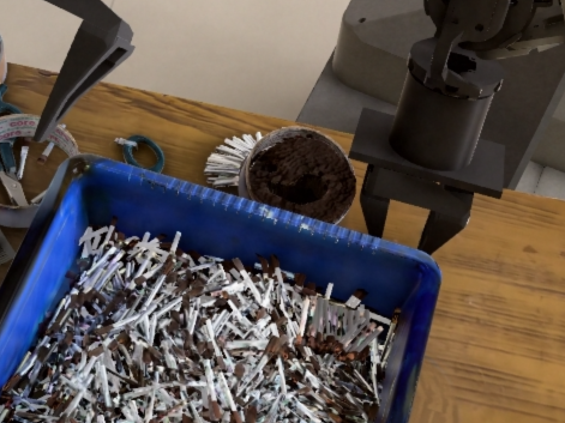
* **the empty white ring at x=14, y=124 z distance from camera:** 80.7 cm
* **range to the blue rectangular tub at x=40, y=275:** 71.6 cm
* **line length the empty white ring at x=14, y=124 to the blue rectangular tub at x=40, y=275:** 14.5 cm
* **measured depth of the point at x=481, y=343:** 77.7 cm
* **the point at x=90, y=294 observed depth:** 72.5 cm
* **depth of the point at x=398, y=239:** 81.6 cm
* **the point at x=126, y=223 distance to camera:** 77.5 cm
